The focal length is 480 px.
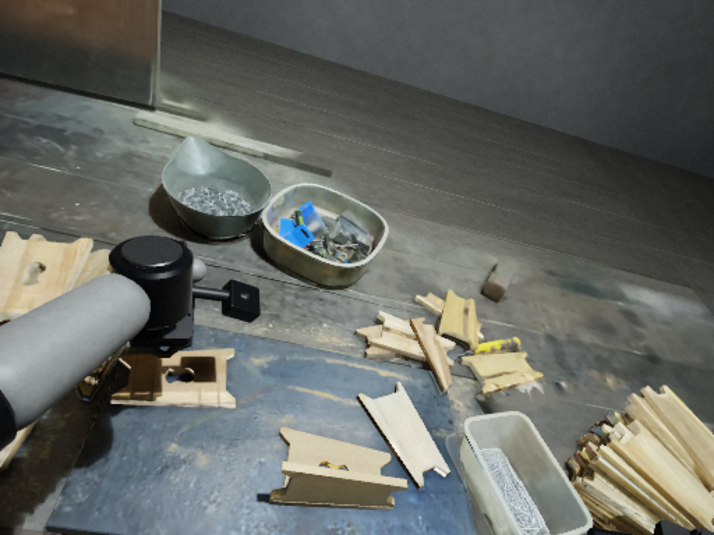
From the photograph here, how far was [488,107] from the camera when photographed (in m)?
2.124

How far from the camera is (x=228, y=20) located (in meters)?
1.916

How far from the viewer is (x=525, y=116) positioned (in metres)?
2.145

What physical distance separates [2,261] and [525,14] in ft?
6.440

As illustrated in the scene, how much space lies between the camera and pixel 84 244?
64.0cm

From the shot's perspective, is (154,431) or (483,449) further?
(483,449)

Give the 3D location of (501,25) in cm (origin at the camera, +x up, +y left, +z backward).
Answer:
(96.2, -57.4, -191.3)

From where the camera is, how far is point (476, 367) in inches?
34.75

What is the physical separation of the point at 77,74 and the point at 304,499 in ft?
3.775

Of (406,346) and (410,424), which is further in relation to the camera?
(406,346)

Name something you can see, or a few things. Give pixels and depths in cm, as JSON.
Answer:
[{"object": "plastic nail tub", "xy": [511, 431], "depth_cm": 75.6}, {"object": "tan keyhole panel", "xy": [145, 389], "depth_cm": 64.9}]

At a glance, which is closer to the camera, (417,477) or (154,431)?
(154,431)

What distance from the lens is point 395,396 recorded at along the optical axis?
760 millimetres

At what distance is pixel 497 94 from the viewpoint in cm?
208.5

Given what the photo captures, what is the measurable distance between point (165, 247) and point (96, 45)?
101.9 centimetres

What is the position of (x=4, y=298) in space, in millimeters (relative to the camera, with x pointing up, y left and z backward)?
(-35, 398, -544)

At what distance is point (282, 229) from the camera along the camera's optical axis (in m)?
1.020

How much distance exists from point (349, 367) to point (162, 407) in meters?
0.288
